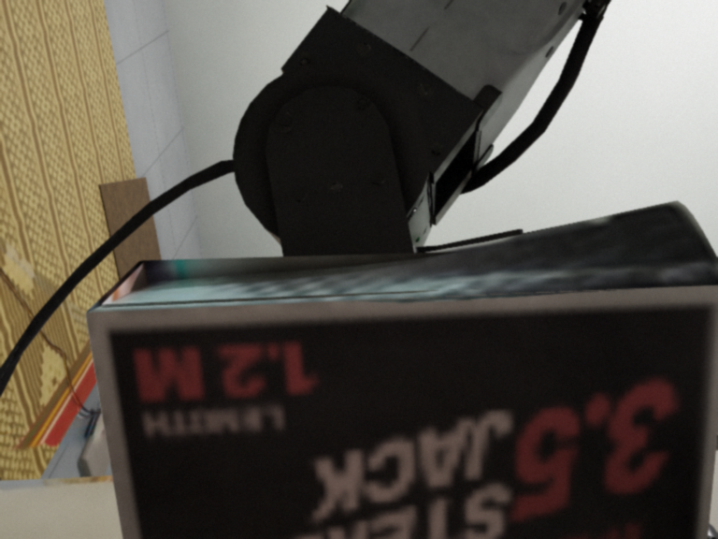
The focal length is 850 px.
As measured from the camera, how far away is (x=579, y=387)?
9.4 cm

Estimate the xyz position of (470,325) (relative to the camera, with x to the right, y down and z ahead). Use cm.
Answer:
(1.2, 0.6, 9.2)

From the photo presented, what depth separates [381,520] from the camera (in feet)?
0.326

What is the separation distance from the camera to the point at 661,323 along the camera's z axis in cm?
9.2

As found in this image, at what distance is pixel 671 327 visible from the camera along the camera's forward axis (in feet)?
0.301

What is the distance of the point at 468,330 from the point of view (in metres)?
0.092

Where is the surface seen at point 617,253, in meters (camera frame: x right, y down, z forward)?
(0.030, -0.002, 0.097)

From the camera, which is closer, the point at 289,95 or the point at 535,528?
the point at 535,528

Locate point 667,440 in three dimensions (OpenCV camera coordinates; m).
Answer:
(0.035, 0.019, 0.096)

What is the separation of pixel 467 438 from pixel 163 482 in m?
0.035

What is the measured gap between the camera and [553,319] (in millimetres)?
92

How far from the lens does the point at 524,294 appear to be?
9.1 centimetres

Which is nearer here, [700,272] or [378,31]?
[700,272]

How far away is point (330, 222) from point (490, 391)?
14.0cm

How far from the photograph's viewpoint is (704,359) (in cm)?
9.3

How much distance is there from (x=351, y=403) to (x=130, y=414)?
0.081 feet

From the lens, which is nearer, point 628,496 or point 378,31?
point 628,496

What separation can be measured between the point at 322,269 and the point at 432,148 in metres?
0.137

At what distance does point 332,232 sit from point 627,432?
0.141 metres

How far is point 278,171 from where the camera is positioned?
0.234m

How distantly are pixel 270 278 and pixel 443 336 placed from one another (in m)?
0.024
